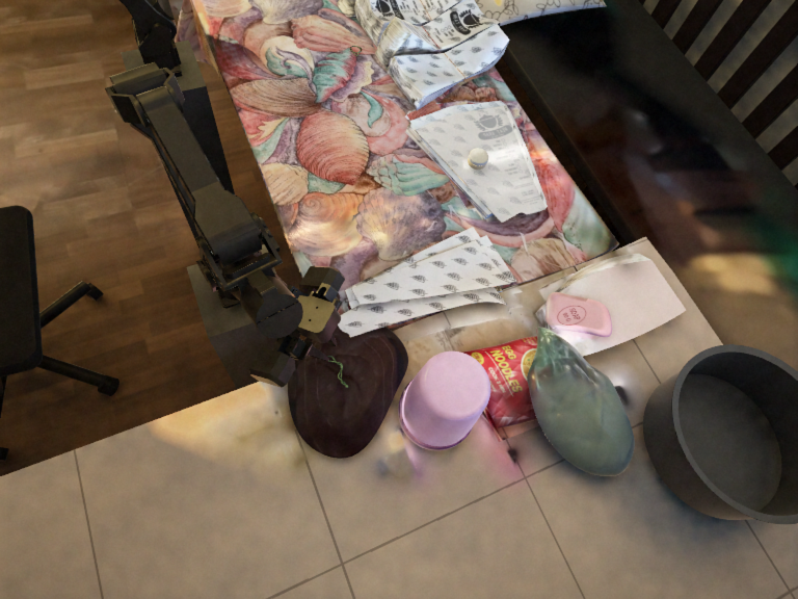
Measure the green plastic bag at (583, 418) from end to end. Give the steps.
True size: about 25.0 cm
Edge pixels: (538, 327), (612, 476)
Size in the image = sqrt((612 - 538)^2 + (476 - 327)^2) = 166 px
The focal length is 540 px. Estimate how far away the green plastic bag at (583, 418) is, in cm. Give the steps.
Distance from the camera = focal length * true size / size in the image = 540 * 25.0 / 166 = 81.3 cm
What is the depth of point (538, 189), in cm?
107.1
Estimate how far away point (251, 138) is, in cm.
106.4
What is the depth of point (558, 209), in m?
1.078
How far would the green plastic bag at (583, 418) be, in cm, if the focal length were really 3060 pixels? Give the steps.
Distance from the camera = focal length * true size / size in the image = 3060 * 25.0 / 166 = 460.8 cm
